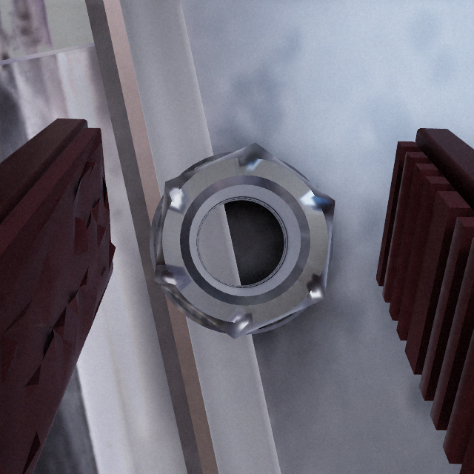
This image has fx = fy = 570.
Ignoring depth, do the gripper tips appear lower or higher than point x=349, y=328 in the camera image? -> The gripper tips are higher in the camera image.
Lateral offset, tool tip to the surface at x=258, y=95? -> Roughly 2 millimeters right.
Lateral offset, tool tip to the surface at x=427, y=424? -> Roughly 32 millimeters right.
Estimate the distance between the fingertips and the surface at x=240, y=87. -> 35 millimeters in a straight line.
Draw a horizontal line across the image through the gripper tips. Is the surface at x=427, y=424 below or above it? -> The surface at x=427, y=424 appears below the gripper tips in the image.
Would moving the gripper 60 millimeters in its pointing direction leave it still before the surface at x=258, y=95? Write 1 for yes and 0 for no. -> 0
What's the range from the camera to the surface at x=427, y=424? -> 102 millimeters, roughly.
